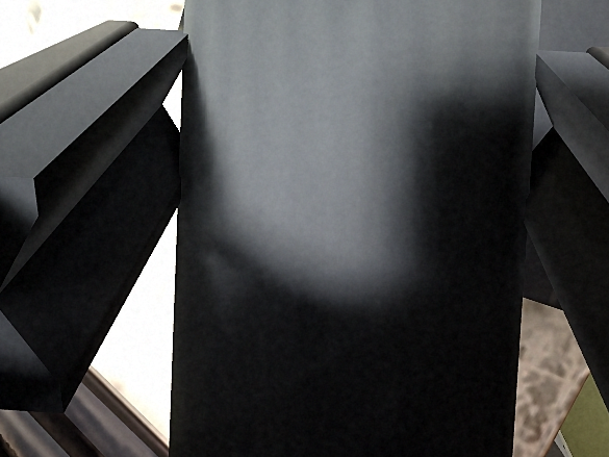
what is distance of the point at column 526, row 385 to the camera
~25 centimetres.
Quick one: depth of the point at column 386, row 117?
~10 centimetres.
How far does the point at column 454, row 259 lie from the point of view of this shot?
~10 centimetres.
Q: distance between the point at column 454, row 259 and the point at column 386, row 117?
~2 centimetres.
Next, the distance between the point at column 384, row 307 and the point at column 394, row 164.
~2 centimetres.
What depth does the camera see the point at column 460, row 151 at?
~10 centimetres.
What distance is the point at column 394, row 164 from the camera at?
~10 centimetres.
